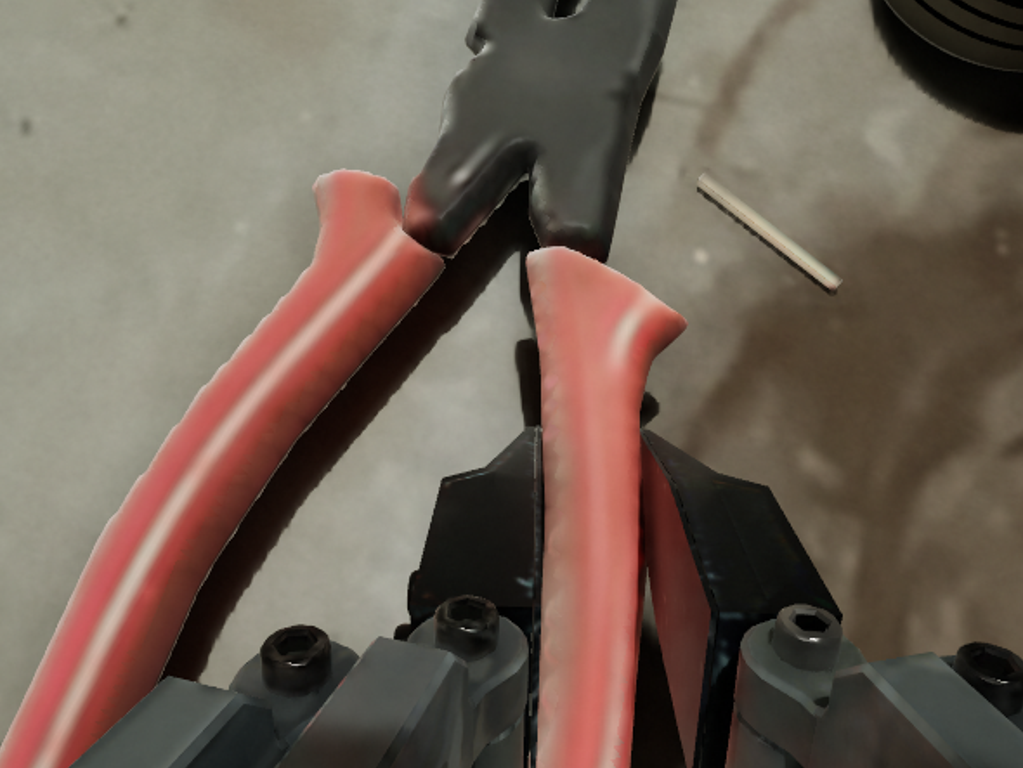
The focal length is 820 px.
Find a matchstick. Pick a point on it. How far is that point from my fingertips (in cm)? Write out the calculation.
Where the fingertips would meet: at (586, 442), depth ≈ 13.4 cm
Matchstick: at (762, 226), depth ≈ 15.9 cm
Ahead = object depth − fingertip depth = 15.9 − 13.4 = 2.5 cm
Right of the fingertips ≈ 3.6 cm
Down from the fingertips ≈ -4.1 cm
Straight-line distance = √(ahead² + right² + down²) = √(2.5² + 3.6² + (-4.1)²) = 6.0 cm
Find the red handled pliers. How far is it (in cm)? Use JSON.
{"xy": [137, 602], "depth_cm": 11.6}
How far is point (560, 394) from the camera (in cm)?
12.2
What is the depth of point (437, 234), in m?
0.135
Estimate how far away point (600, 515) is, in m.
0.114
